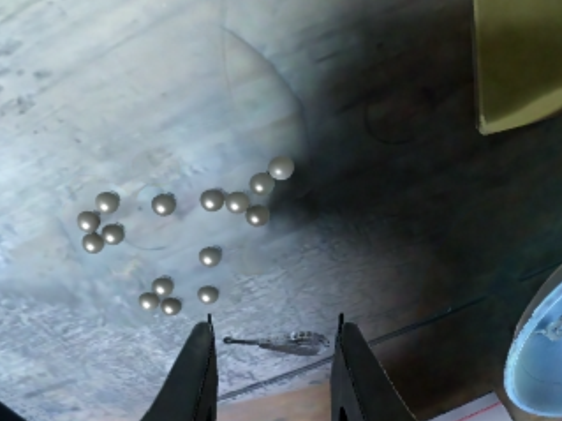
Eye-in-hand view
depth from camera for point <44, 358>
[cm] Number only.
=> 18.9
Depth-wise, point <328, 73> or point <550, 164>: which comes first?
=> point <328, 73>
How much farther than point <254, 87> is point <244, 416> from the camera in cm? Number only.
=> 8.0
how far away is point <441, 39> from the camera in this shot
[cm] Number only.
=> 13.5
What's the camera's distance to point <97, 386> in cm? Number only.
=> 20.0
